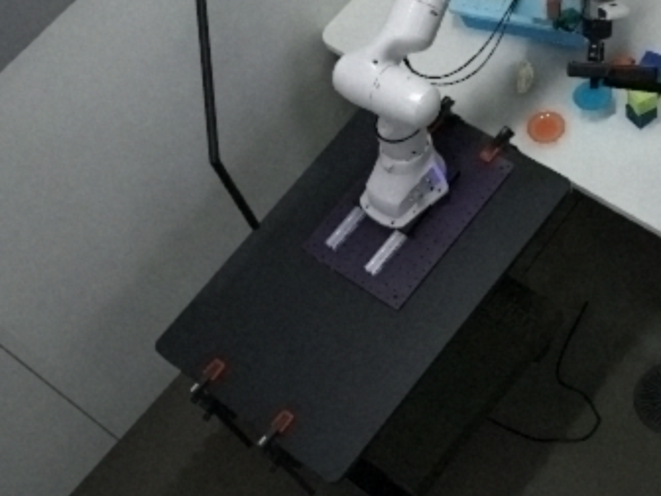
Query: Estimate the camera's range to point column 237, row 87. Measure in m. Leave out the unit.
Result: 3.09
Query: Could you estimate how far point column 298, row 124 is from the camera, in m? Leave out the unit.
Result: 3.38
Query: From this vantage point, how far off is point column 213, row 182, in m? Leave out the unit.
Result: 3.22
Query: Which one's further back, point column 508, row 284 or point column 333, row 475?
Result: point column 508, row 284
